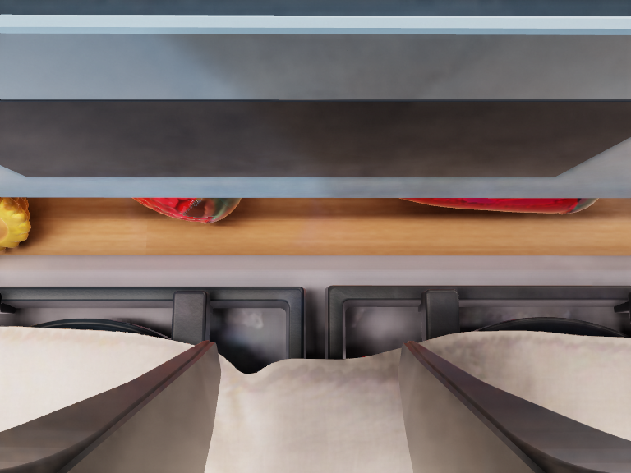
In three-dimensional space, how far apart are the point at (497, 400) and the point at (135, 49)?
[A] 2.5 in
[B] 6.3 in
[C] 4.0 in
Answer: [A] 2.5 in
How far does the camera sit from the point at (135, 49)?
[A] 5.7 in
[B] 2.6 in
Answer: [B] 2.6 in
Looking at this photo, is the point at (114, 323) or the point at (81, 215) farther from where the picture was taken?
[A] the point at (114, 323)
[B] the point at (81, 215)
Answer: [B] the point at (81, 215)
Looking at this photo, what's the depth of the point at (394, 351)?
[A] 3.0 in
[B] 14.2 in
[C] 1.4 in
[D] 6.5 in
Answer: [D] 6.5 in
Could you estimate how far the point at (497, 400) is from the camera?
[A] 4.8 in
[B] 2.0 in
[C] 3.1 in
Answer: [C] 3.1 in
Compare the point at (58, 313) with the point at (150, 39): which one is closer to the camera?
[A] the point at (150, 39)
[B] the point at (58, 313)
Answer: [A] the point at (150, 39)
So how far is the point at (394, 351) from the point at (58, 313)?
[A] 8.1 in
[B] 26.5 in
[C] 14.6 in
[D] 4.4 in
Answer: [D] 4.4 in
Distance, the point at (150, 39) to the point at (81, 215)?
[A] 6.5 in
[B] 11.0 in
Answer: [A] 6.5 in
